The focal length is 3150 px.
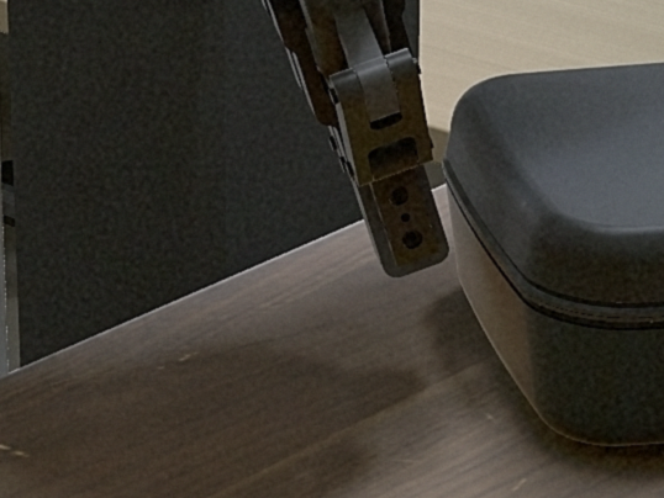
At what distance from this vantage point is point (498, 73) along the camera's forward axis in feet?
6.62

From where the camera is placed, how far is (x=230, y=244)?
57.06 inches

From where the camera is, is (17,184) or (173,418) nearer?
(173,418)

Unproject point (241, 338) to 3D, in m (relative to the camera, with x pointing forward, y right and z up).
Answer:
(1.035, -0.030, -0.029)

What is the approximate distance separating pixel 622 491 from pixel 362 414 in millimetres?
92

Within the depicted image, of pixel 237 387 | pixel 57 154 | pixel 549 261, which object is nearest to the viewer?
pixel 549 261

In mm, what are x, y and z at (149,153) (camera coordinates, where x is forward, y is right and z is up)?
(1462, -85, 44)

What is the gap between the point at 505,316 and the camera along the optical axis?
98.1cm

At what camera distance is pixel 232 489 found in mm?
935

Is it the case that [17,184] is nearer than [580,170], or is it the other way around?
[580,170]

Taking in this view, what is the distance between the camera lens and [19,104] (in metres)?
1.51

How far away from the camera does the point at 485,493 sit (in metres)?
0.93

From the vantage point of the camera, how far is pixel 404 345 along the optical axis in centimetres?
103.0

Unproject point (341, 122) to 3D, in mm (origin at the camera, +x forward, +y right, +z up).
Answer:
(935, 3, 38)

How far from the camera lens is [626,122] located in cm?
101.0

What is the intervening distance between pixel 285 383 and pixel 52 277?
54.6cm

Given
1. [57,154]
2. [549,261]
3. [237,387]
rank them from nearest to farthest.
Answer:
1. [549,261]
2. [237,387]
3. [57,154]

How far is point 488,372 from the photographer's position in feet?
3.32

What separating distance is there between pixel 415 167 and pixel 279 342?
102 mm

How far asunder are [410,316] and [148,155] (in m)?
0.43

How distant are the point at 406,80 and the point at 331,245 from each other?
0.668ft
